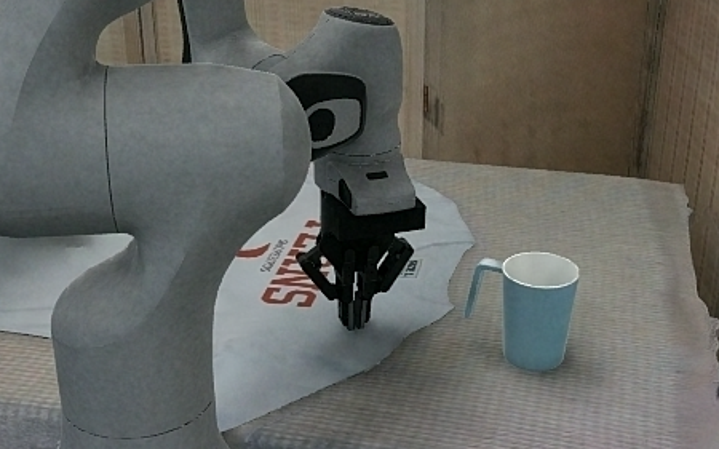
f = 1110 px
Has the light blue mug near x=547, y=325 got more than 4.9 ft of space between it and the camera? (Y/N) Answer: N
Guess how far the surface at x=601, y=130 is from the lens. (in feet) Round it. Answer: 6 ft
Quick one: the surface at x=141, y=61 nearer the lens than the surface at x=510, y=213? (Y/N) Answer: N
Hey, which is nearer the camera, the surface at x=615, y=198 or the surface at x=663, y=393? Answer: The surface at x=663, y=393
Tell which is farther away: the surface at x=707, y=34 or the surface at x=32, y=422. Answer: The surface at x=707, y=34
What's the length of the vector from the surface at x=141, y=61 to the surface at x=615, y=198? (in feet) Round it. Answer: 3 ft
